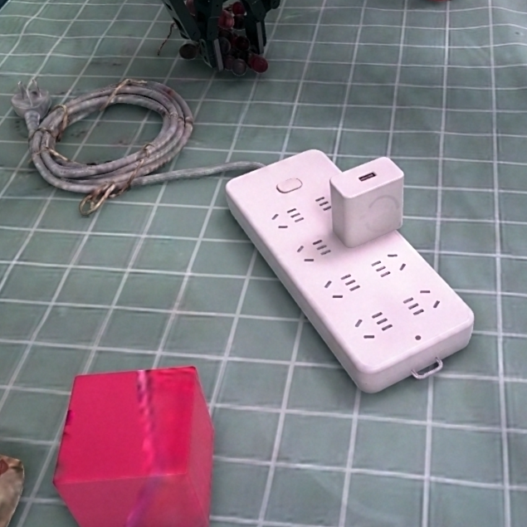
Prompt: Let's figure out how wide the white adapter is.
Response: about 5.6 cm

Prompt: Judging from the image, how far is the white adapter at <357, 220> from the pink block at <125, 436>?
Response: about 22.6 cm

